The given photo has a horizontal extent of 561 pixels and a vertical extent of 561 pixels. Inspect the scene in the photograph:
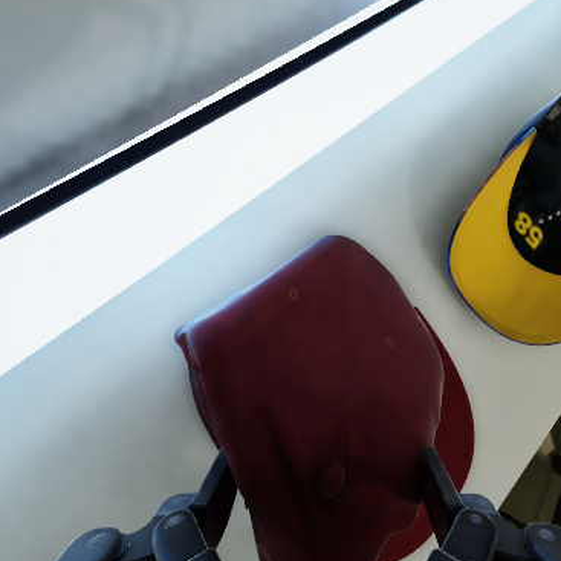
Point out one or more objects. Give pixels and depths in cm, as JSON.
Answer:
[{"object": "maroon cap", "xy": [356, 352], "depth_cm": 14.3}]

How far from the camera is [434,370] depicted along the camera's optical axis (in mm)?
172

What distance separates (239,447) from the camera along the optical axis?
0.117m

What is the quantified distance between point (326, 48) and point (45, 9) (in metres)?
0.142

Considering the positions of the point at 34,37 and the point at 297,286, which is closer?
the point at 34,37

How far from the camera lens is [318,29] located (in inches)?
6.52

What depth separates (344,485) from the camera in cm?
12.4

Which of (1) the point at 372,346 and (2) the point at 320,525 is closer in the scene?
(2) the point at 320,525

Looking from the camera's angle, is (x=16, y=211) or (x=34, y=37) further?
(x=16, y=211)

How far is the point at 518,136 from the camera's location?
0.646 feet

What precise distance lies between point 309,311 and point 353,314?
0.030 metres

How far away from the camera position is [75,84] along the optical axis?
116mm

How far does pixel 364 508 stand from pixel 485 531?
47 mm

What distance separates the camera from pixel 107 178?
167 millimetres

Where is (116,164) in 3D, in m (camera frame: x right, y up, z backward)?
(-0.076, 0.062, -0.163)

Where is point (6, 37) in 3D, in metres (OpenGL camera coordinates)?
(-0.070, 0.068, -0.088)

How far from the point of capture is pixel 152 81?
13.4 cm

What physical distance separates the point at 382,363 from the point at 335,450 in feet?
0.148
